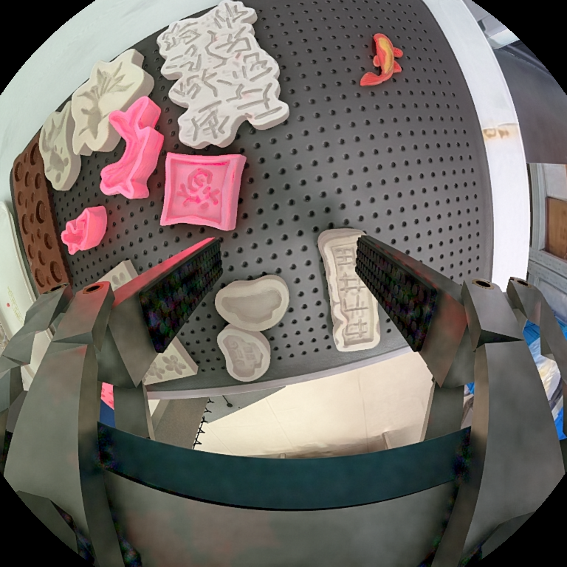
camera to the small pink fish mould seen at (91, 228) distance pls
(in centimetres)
approx. 16.4 centimetres

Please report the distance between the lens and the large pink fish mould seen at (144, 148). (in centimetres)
approx. 13.8 centimetres

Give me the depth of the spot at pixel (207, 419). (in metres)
approx. 1.046 metres

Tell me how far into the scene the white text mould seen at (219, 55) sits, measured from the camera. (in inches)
approx. 4.7 inches

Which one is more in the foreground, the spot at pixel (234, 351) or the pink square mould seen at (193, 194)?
the pink square mould seen at (193, 194)

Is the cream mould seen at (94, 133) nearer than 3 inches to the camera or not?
no

